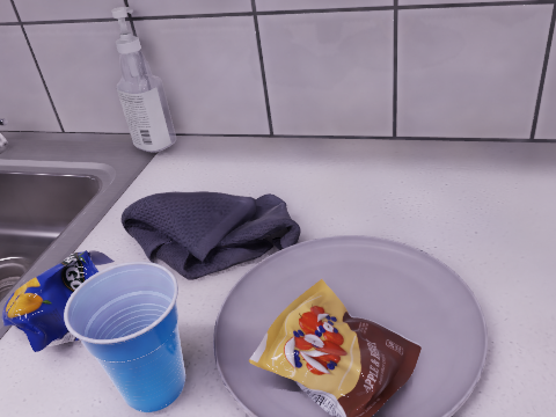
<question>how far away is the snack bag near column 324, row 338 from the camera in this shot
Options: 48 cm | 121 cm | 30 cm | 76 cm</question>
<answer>48 cm</answer>
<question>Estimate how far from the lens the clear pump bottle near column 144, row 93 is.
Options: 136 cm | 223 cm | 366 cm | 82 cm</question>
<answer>82 cm</answer>
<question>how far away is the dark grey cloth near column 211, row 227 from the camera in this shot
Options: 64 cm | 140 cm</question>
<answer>64 cm</answer>
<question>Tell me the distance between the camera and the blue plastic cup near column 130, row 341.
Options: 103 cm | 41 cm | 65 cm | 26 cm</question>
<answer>41 cm</answer>
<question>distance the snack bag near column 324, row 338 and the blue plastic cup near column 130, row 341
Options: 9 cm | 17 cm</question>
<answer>17 cm</answer>
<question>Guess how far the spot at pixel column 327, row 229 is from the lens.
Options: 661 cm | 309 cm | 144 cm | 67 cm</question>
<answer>67 cm</answer>
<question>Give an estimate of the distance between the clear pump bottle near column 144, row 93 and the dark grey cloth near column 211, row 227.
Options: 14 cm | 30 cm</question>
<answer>30 cm</answer>
